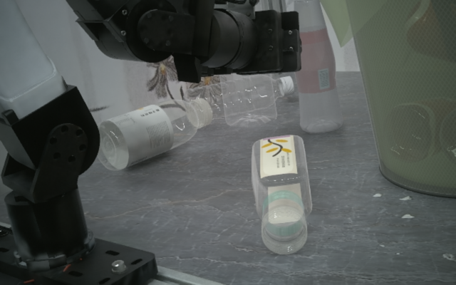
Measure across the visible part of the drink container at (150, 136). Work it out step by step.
Physical size ≈ 6.6 cm
Endpoints: (141, 108), (157, 154)
Size in the image = √((157 - 141)² + (154 - 108)²) = 49 px
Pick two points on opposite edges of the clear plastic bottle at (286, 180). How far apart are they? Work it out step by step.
Physical size ≈ 5.3 cm
Endpoints: (252, 185), (308, 177)
Size in the image = √((308 - 252)² + (185 - 177)²) = 57 px
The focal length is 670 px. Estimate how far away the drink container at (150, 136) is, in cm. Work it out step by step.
Distance = focal length · physical size / size in the image = 670 · 6.6 / 49 = 90.2 cm
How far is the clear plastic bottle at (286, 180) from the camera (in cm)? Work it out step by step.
Distance = focal length · physical size / size in the image = 670 · 5.3 / 57 = 62.3 cm
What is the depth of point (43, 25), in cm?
96.3
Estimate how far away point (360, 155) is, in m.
0.789
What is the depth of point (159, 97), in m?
1.137
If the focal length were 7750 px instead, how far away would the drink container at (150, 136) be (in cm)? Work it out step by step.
Distance = focal length · physical size / size in the image = 7750 · 6.6 / 49 = 1043.9 cm
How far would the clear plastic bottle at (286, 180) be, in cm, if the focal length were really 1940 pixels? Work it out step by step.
Distance = focal length · physical size / size in the image = 1940 · 5.3 / 57 = 180.4 cm
